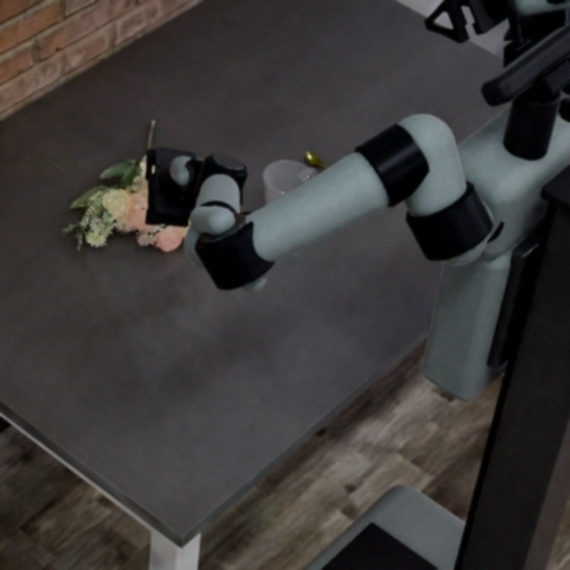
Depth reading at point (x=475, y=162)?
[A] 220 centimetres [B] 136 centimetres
A
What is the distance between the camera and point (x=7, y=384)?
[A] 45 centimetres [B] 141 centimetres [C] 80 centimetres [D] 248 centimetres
D
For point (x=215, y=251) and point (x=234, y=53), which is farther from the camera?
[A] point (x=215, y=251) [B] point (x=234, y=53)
B
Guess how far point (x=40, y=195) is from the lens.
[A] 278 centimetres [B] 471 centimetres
A
